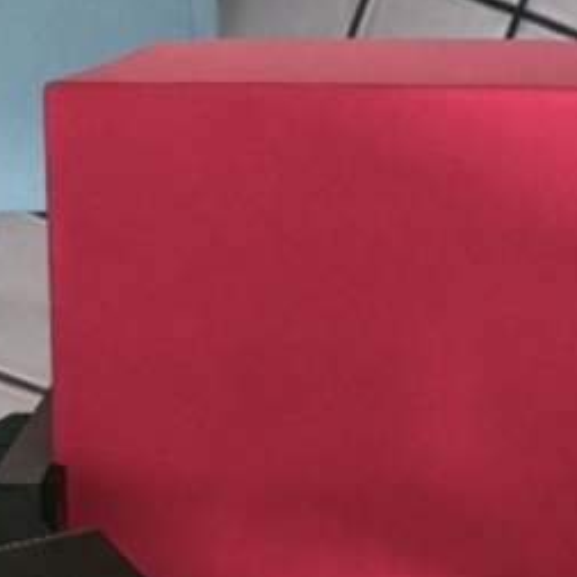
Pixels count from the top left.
What's the camera's distance to the spot at (507, 315)? Answer: about 5.2 inches
Tell me the distance from the viewpoint to the spot at (30, 110). Answer: about 11.5 inches
how far away is the spot at (566, 60) from the camera in this shot Answer: about 6.3 inches
Tell me how much more distant the spot at (103, 10) is than the spot at (352, 210). Answer: about 6.1 inches
